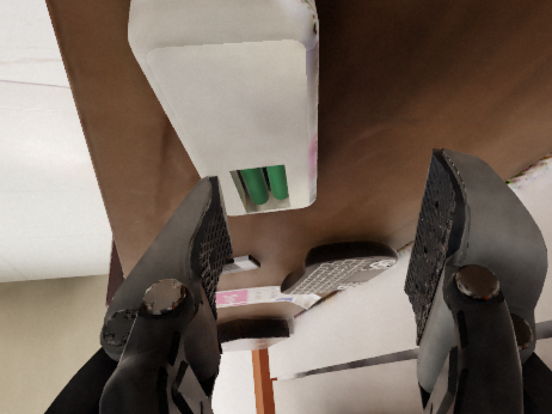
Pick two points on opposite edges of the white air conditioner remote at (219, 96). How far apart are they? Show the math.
Actual span ≈ 5.1 cm
Edge pixels: (157, 99), (317, 92)
Span in pixels = √((317 − 157)² + (99 − 92)²) = 160 px
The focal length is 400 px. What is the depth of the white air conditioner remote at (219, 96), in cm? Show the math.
Distance from the camera = focal length × actual span / span in pixels = 400 × 5.1 / 160 = 12.7 cm
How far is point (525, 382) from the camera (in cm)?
8.1
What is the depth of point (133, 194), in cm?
22.6
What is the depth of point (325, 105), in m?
0.179
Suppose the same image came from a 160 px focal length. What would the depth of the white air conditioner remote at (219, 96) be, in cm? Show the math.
Distance from the camera = focal length × actual span / span in pixels = 160 × 5.1 / 160 = 5.1 cm
